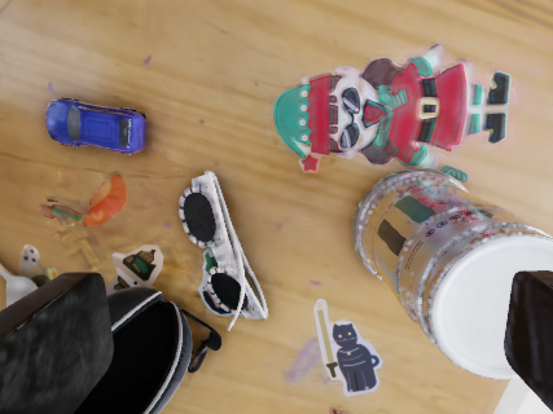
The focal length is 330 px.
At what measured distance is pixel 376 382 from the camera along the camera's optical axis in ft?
0.912

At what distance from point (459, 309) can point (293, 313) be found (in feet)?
0.529

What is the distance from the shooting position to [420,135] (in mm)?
234

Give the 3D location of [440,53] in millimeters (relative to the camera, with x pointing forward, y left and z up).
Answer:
(221, -114, 107)

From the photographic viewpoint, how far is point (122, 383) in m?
0.299

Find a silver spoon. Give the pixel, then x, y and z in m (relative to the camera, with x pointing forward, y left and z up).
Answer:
(14, 286), at (0.287, 0.218, -0.067)

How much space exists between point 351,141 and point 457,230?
12.0 centimetres

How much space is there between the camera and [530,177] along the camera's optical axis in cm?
23.2

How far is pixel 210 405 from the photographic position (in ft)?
0.975

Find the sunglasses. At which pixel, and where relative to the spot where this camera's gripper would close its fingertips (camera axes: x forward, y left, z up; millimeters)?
(200, 224), offset (164, 64, 8)

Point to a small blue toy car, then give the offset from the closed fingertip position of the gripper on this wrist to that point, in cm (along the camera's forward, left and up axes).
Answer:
(83, 127), offset (14.9, 13.9, 7.5)

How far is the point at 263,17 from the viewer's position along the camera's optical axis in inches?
8.97

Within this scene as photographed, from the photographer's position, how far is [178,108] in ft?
0.807

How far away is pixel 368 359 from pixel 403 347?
1.22 inches

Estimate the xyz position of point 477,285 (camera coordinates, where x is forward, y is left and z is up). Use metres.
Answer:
(0.127, -0.081, -0.031)

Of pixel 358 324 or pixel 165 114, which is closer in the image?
pixel 165 114

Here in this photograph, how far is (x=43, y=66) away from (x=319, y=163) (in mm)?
214

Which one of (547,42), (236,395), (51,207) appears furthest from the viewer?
(236,395)

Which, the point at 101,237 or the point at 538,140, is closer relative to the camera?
the point at 538,140

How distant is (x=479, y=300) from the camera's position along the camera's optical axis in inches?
5.05
